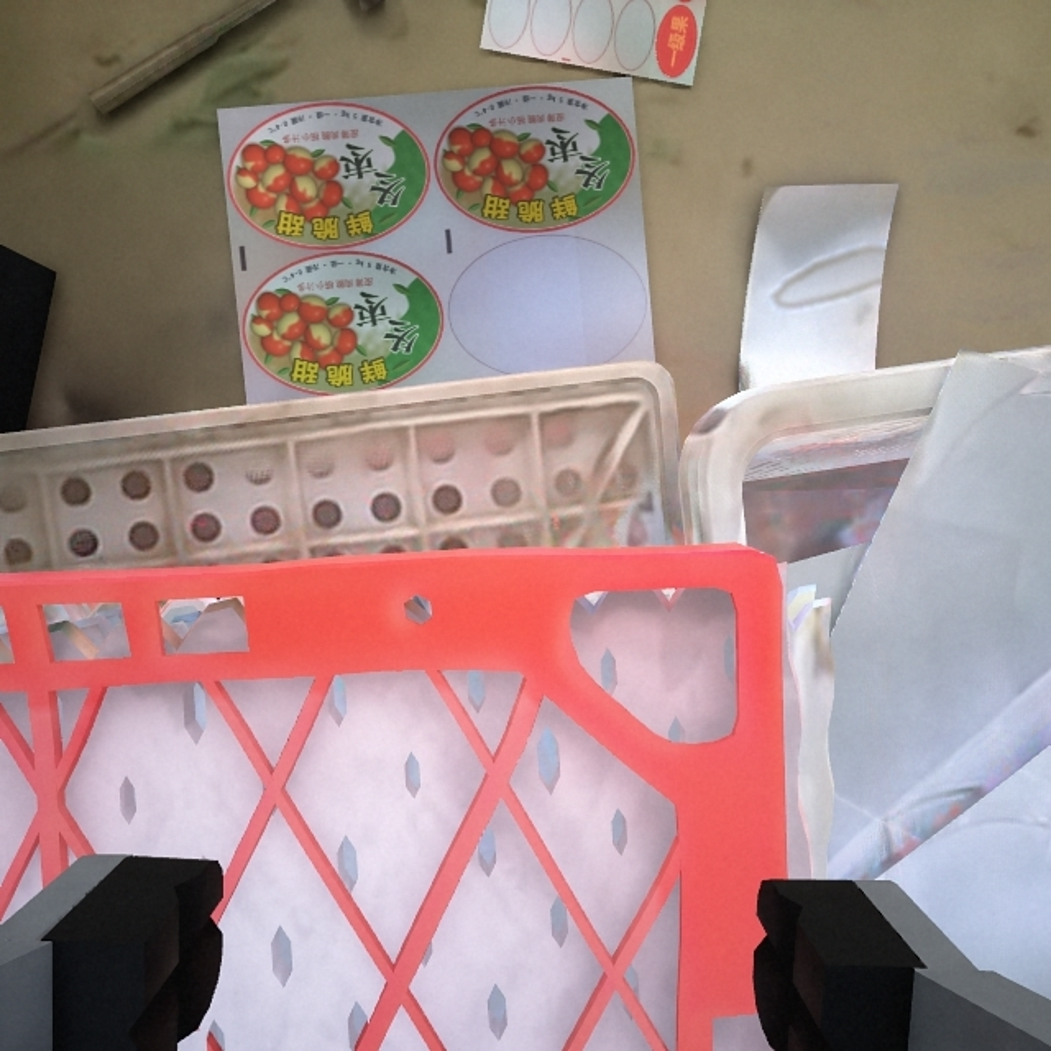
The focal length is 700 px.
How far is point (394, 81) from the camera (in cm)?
57.7
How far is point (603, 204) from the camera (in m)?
0.580
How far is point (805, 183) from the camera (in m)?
0.586
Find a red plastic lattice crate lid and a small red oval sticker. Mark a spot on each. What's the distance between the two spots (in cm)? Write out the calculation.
Red plastic lattice crate lid: at (301, 601), depth ≈ 13.6 cm
Small red oval sticker: at (675, 53), depth ≈ 57.7 cm
Offset across the image ≈ 43.9 cm
Depth offset = 57.7 − 13.6 = 44.1 cm
Straight-line distance = √(offset across the image² + depth offset²) = √(43.9² + 44.1²) = 62.2 cm
